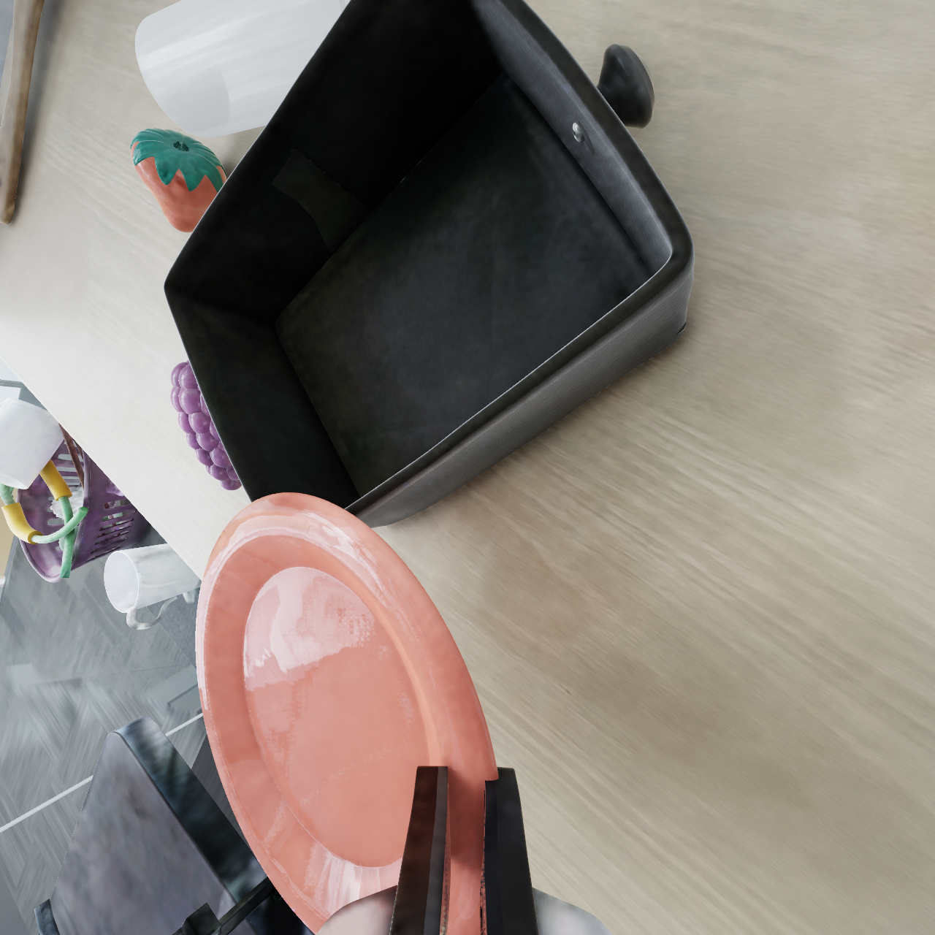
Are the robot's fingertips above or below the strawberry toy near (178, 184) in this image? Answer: below
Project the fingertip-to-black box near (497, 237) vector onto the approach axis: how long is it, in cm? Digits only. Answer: 8.6
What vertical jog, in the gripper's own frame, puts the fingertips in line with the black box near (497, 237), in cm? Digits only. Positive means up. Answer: 17.0
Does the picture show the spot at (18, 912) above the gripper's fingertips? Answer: no
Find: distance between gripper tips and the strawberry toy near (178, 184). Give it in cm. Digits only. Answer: 31.2
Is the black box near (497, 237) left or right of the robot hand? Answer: right
